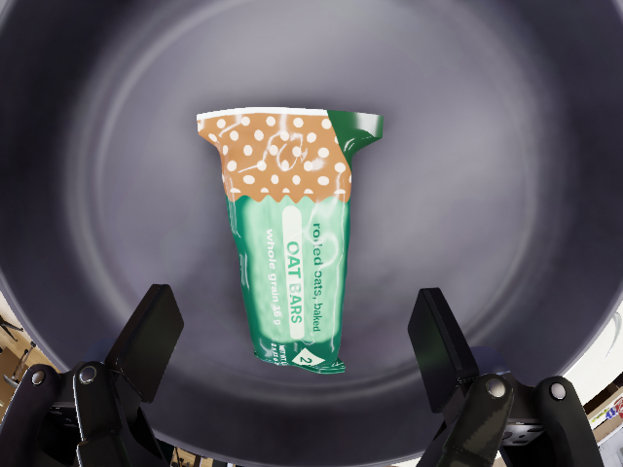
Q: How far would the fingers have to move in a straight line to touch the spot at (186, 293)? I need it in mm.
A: 67 mm
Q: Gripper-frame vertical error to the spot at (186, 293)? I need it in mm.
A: 24 mm down
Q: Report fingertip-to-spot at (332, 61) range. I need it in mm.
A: 83 mm
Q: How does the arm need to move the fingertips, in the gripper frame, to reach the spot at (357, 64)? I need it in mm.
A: 23 mm right, 78 mm up, 21 mm forward
